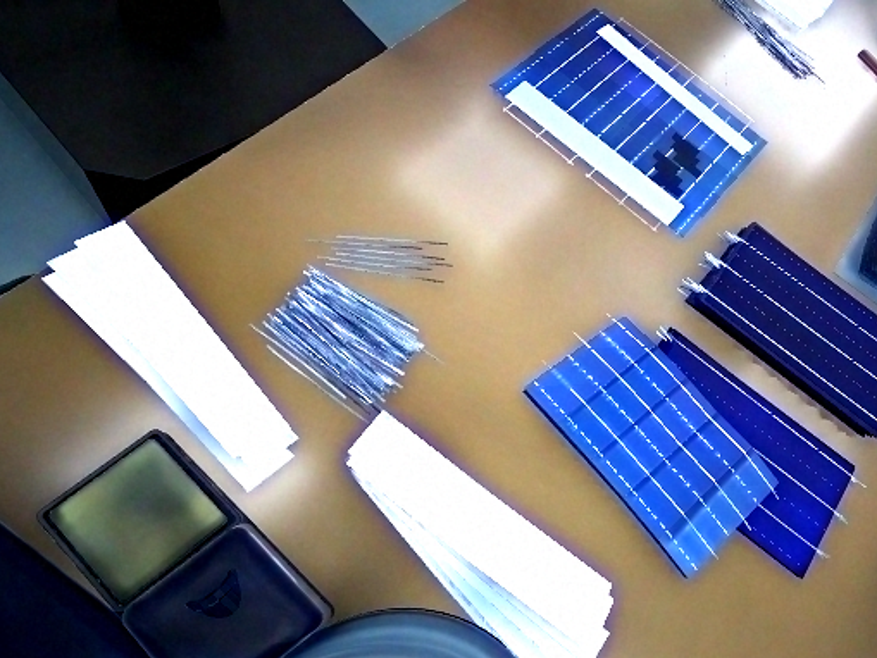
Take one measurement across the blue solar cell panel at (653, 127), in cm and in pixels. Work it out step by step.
Real size ≈ 21.6 cm
Opposite edges: (546, 43), (728, 186)
Apparent size = √((728 - 546)² + (186 - 43)²) = 231 px
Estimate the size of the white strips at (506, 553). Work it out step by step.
Real size ≈ 18.0 cm
Opposite edges: (363, 443), (601, 626)
Apparent size = √((601 - 363)² + (626 - 443)²) = 300 px
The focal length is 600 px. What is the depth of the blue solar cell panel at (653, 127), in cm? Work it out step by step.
Distance from the camera = focal length × real size / apparent size = 600 × 21.6 / 231 = 56.1 cm
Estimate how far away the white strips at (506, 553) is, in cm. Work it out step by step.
Distance from the camera = focal length × real size / apparent size = 600 × 18.0 / 300 = 36.0 cm
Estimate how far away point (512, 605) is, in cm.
35.9
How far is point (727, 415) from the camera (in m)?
0.453
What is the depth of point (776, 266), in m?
0.510
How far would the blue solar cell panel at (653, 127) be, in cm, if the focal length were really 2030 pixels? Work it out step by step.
Distance from the camera = focal length × real size / apparent size = 2030 × 21.6 / 231 = 189.8 cm
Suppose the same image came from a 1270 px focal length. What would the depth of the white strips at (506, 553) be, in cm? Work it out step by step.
Distance from the camera = focal length × real size / apparent size = 1270 × 18.0 / 300 = 76.2 cm
